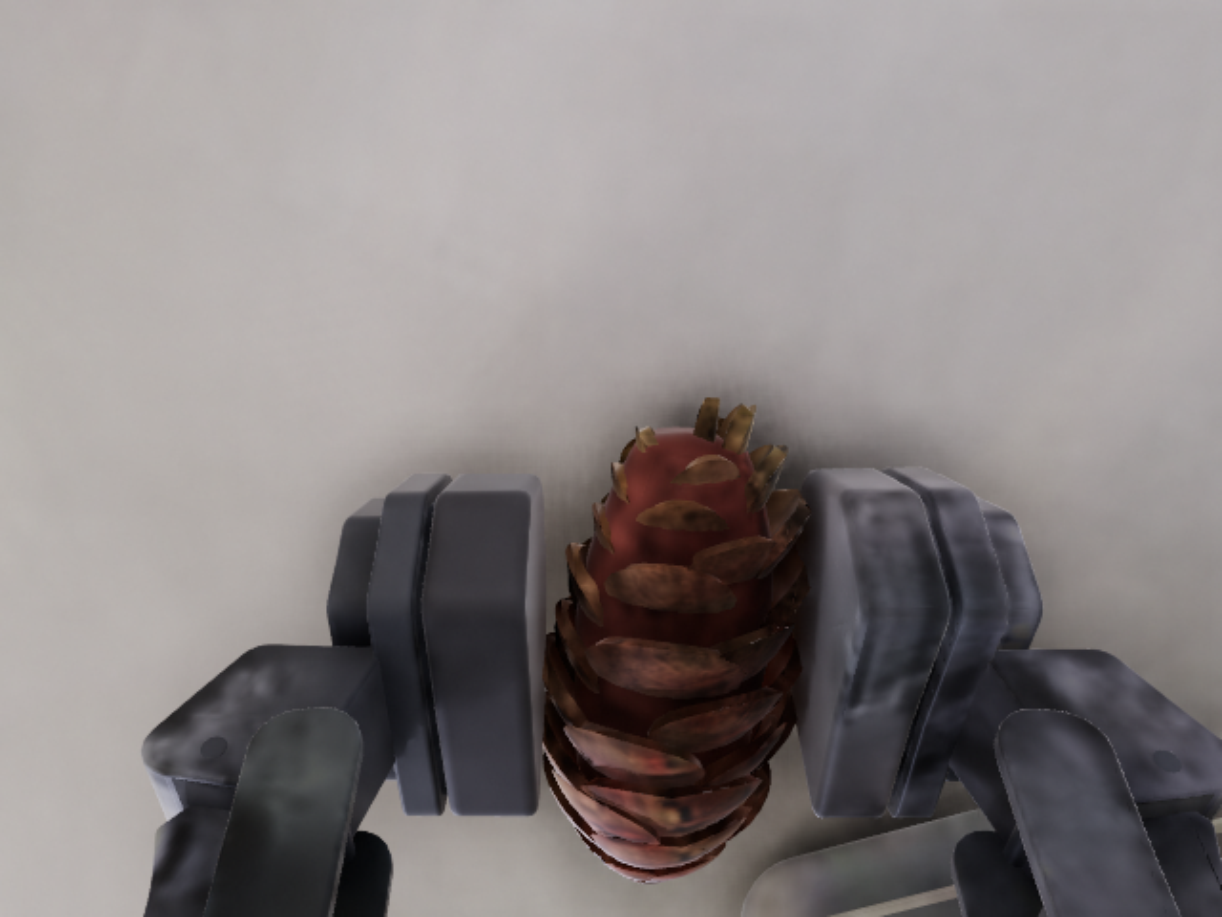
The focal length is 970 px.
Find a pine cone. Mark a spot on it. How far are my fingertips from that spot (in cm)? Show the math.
Where the fingertips would meet: pixel (668, 522), depth ≈ 12.8 cm
Pine cone: pixel (673, 631), depth ≈ 11.2 cm
Forward = object depth - fingertip depth = 11.2 - 12.8 = -1.6 cm
Right of the fingertips ≈ 0.0 cm
Down from the fingertips ≈ 1.2 cm
Distance = √(forward² + right² + down²) = √((-1.6)² + 0.0² + 1.2²) = 2.0 cm
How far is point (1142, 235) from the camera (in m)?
0.13
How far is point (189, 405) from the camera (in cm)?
13.1
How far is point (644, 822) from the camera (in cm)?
11.9
